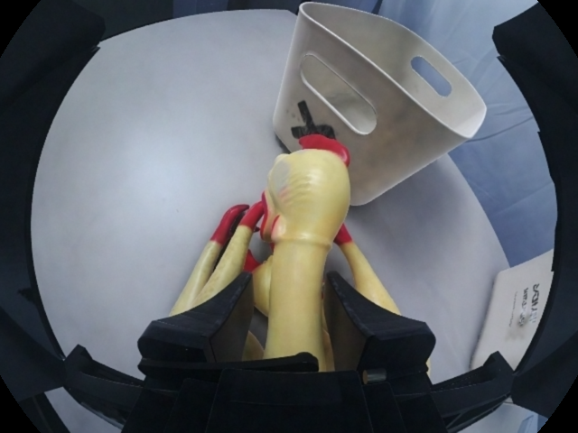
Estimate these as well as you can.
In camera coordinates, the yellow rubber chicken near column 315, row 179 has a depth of 10.8 cm.
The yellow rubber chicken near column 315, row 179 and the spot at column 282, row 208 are 2.3 cm apart.
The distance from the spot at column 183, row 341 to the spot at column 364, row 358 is 5.0 cm.
